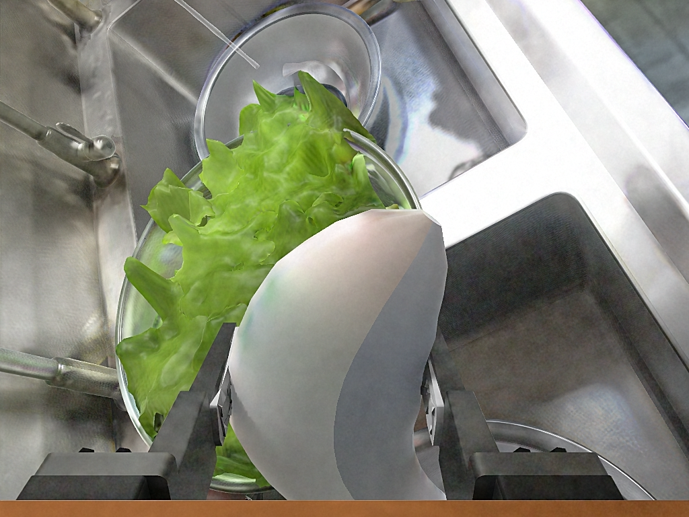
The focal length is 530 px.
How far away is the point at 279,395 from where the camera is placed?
0.148m

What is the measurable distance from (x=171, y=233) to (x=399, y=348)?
0.331 m

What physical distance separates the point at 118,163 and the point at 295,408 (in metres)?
0.581

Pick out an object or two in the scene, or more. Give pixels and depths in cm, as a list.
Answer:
- steel tap [103, 168]: 63.3 cm
- metal tap [40, 132]: 57.0 cm

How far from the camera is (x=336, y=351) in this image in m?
0.140

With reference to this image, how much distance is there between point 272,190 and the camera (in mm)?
404

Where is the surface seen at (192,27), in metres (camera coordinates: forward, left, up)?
(0.809, 0.233, 0.355)

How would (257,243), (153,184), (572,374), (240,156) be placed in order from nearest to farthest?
(257,243), (240,156), (572,374), (153,184)

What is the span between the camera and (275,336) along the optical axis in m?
0.140

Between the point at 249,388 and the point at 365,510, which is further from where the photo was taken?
the point at 249,388

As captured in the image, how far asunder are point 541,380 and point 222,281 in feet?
1.194

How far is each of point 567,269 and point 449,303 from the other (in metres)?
0.131

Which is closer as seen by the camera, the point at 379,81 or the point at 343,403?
the point at 343,403

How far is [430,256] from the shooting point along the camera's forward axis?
5.40 inches

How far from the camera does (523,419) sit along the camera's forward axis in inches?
22.03

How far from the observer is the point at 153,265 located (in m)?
0.468

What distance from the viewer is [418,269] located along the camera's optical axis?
137 mm

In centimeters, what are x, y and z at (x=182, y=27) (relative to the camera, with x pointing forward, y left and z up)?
(80.4, 24.7, 35.2)
